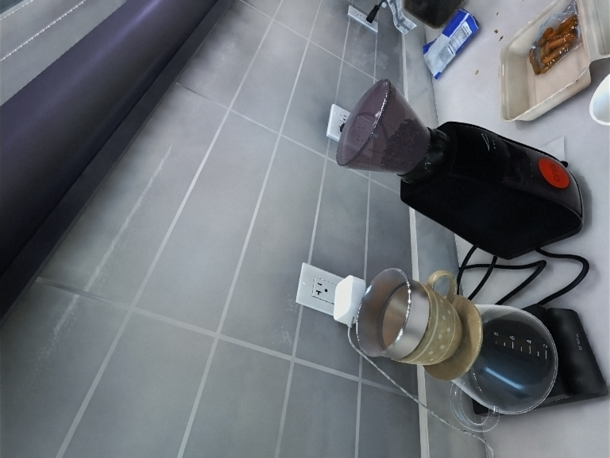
Input: The surface at [295, 215] and the surface at [78, 94]: which is further from the camera?
Output: the surface at [295, 215]
Input: The coffee dripper at [440, 357] and the metal filter at [402, 320]: which is further from the camera?
Output: the metal filter
Input: The black coffee grinder at [480, 205] and the plastic bag at [554, 49]: which is further from the camera?
Output: the plastic bag
Input: The glass coffee carafe at [502, 371] and the surface at [12, 179]: which is further from the camera?
Output: the glass coffee carafe at [502, 371]
Input: The surface at [93, 223] and the surface at [415, 85]: which is further from the camera?
Output: the surface at [415, 85]
Input: What distance separates the plastic bag at [554, 49] from the black coffee grinder at [480, 205]? Give it in inches.
Output: 15.4 in
Input: Depth of the surface at [249, 435] from the viewer? Give it in inches.
Output: 15.5 in
Input: i need the depth for the surface at [86, 120]
Give it in inches.
Output: 15.8 in
